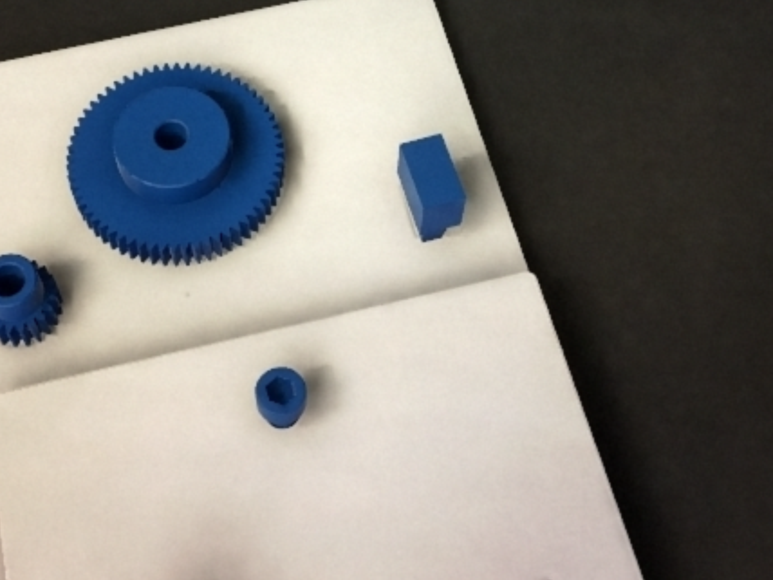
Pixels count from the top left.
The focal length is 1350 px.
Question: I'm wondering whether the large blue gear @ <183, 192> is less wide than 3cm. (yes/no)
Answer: no

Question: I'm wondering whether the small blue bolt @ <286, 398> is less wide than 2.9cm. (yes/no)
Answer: yes

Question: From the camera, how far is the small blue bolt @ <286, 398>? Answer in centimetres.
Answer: about 33.8cm

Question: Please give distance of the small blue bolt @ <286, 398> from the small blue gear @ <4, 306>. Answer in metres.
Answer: about 0.079m

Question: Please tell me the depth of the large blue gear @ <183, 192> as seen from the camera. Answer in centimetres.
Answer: about 37.4cm

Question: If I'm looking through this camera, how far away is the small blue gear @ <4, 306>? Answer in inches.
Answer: about 14.0in

